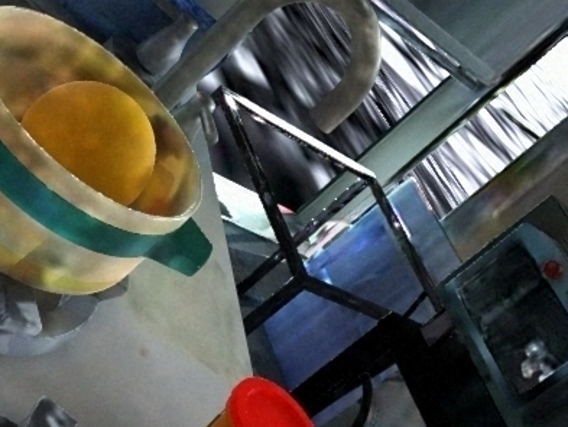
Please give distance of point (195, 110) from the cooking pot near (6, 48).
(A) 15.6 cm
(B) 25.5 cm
(A)
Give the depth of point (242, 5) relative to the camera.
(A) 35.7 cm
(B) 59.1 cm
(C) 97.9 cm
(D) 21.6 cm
(B)
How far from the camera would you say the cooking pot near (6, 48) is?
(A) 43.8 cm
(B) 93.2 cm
(A)
